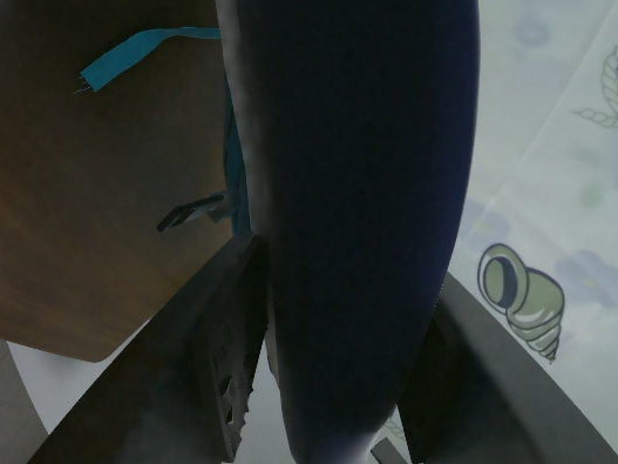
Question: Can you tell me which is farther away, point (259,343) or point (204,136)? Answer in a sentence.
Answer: Comparing how far point (259,343) and point (204,136) are from the camera, the farther is point (204,136).

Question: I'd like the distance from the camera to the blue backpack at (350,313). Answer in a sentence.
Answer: The blue backpack at (350,313) is at a depth of 3.6 cm.

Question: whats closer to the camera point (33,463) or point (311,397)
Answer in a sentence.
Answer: In the depth comparison of point (33,463) and point (311,397), the closer one is point (33,463).

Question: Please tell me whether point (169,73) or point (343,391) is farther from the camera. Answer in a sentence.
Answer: Comparing point (169,73) with point (343,391), the object at greater depth is point (169,73).

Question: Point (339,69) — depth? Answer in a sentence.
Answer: The camera's distance to point (339,69) comes out to 3.2 cm.

